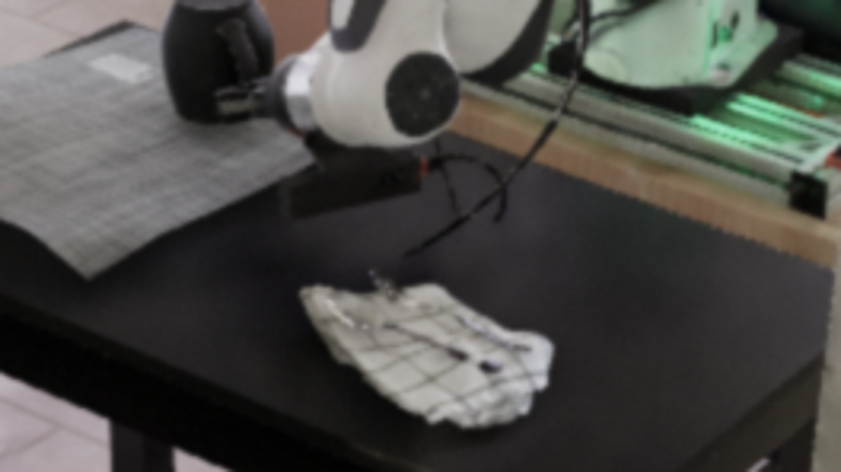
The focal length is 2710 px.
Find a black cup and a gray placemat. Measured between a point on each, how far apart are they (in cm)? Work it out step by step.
Black cup: pixel (237, 39), depth ≈ 249.8 cm
Gray placemat: pixel (90, 196), depth ≈ 239.5 cm
Difference in the image plane ≈ 19.0 cm
Depth difference = 249.8 - 239.5 = 10.3 cm
Straight-line distance = √(difference in the image plane² + depth difference²) = √(19.0² + 10.3²) = 21.6 cm
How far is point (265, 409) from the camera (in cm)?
219.0
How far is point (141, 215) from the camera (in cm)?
238.2
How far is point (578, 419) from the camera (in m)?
2.212
